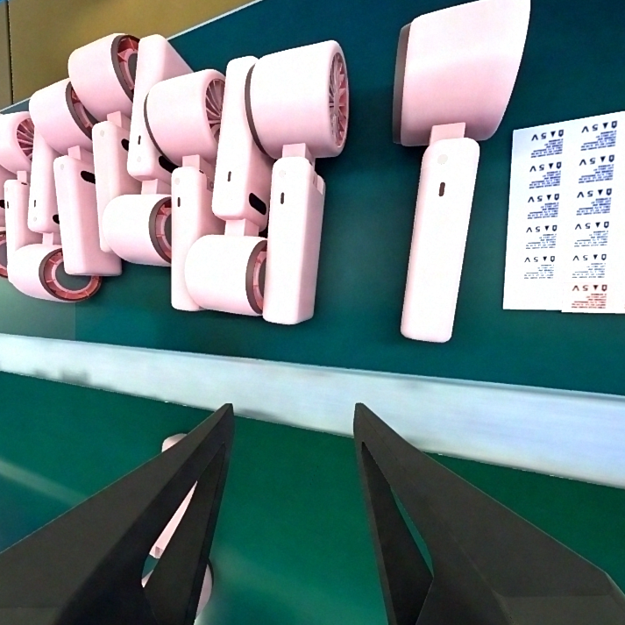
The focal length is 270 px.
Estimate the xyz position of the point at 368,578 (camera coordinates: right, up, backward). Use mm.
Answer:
(48, -227, -225)

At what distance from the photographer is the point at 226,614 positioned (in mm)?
274

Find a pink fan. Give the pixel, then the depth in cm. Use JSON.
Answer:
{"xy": [471, 65], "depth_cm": 13.3}

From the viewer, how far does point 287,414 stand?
23.3 cm

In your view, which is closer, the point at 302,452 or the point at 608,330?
the point at 608,330

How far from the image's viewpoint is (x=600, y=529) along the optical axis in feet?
0.576

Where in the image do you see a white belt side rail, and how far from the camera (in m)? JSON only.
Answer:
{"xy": [284, 394], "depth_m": 0.233}

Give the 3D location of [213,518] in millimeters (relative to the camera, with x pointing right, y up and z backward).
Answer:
(-32, -68, -85)

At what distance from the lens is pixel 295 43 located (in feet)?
0.723

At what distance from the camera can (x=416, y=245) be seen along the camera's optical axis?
154mm

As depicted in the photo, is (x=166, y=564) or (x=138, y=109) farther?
(x=138, y=109)

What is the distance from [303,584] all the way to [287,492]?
8.7 cm

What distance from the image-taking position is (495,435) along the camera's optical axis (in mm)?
184

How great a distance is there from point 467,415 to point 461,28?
21.8cm

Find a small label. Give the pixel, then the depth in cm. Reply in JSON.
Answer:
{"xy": [594, 294], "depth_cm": 16.4}

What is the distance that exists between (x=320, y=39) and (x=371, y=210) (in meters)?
0.143

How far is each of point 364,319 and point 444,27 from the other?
0.165 m

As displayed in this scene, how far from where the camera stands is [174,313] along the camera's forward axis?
0.271 m

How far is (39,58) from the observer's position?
55.1 cm

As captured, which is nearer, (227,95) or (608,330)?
(608,330)
